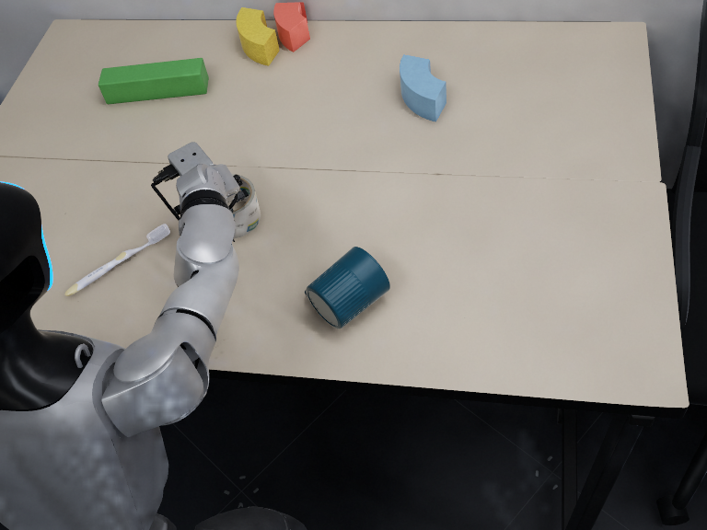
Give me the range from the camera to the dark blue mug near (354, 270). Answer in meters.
1.11 metres.
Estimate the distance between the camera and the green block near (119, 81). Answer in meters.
1.47 metres.
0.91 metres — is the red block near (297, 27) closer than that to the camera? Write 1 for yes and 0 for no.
0
